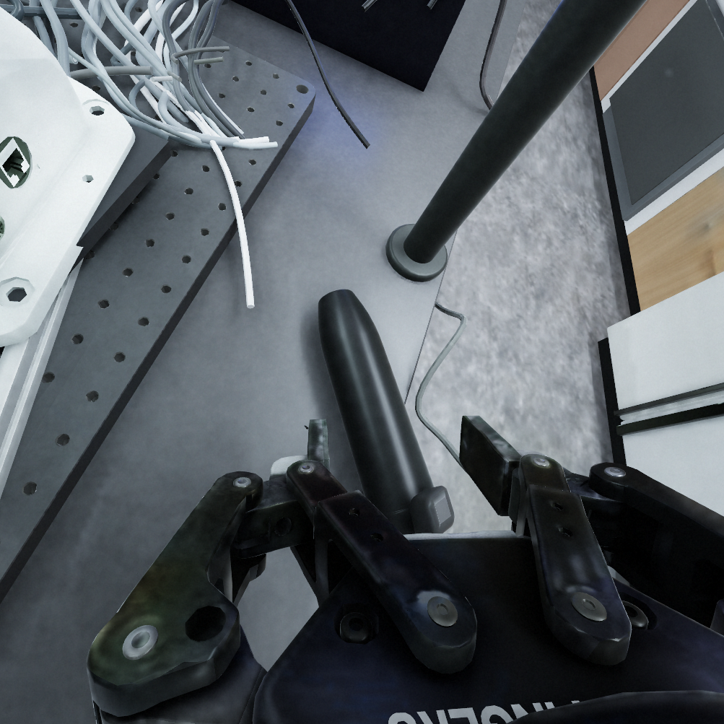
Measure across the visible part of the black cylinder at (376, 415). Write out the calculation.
True size ≈ 3.9 cm
Edges: (345, 430), (404, 404)
Apparent size = √((404 − 345)² + (430 − 404)²) = 64 px
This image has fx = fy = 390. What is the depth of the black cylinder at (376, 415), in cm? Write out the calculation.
Depth = focal length × true size / apparent size = 390 × 3.9 / 64 = 23.8 cm
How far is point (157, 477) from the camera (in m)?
0.219
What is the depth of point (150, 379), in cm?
23.8
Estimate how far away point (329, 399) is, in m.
0.259
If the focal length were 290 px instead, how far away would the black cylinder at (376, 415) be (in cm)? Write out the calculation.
Depth = focal length × true size / apparent size = 290 × 3.9 / 64 = 17.7 cm
